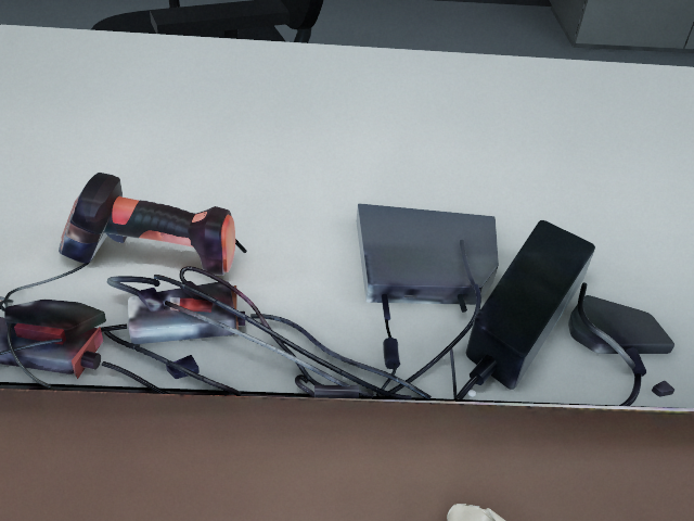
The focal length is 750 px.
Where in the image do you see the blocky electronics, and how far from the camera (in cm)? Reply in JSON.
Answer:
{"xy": [49, 357], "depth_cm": 71.9}

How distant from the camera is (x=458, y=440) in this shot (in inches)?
27.17

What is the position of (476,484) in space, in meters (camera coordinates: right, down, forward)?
(0.113, 0.196, 0.657)

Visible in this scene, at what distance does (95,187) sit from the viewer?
79.8 centimetres

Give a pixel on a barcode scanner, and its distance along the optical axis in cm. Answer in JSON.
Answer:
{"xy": [106, 214], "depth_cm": 80.2}

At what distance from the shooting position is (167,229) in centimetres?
80.9

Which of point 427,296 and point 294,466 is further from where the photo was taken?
point 427,296

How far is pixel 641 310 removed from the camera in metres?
0.832

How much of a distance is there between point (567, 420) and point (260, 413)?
291 millimetres

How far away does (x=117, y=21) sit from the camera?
1883 millimetres

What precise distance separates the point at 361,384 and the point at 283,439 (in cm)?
9.9

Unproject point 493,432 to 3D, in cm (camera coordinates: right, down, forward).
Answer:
(13.7, 16.0, 69.9)

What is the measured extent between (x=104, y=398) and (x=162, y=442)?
7.6cm

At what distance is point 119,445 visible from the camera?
661 millimetres

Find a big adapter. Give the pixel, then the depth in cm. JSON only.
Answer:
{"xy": [562, 265], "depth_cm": 82.1}

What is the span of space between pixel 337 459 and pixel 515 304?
0.246 m

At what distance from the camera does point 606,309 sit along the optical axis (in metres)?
0.829

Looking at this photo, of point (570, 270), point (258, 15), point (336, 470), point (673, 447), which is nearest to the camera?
point (336, 470)

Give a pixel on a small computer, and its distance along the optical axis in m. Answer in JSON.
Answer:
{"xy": [405, 264], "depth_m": 0.844}

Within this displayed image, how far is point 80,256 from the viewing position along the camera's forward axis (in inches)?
32.69

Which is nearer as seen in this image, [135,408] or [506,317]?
[135,408]
